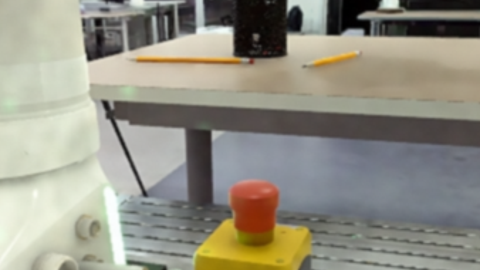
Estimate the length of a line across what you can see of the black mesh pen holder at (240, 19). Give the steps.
Real size ≈ 7.8 cm
Edge pixels: (233, 21), (286, 21)
Size in the image = 286 - 233 = 53 px
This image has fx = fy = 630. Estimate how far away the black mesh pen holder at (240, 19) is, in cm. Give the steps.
Distance from the camera = focal length × real size / size in the image = 630 × 7.8 / 53 = 92.7 cm
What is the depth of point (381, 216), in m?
2.725
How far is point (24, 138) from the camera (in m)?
0.400
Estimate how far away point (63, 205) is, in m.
0.418
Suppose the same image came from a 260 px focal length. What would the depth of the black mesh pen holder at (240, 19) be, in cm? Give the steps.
Distance from the camera = focal length × real size / size in the image = 260 × 7.8 / 53 = 38.3 cm
